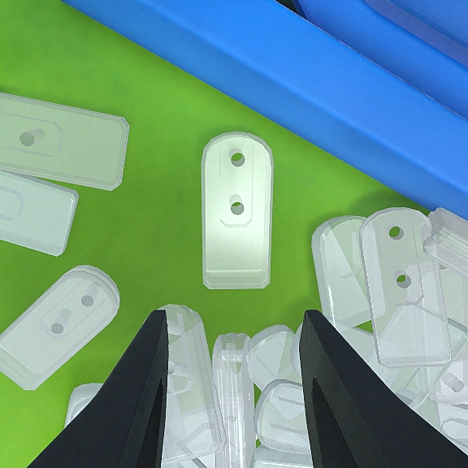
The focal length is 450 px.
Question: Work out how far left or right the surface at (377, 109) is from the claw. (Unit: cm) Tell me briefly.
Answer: 3.4 centimeters to the right, approximately.

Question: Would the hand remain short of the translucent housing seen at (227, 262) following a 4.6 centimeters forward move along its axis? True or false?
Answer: false

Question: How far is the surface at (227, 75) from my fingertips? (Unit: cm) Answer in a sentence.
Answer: Distance is 6.4 centimeters.

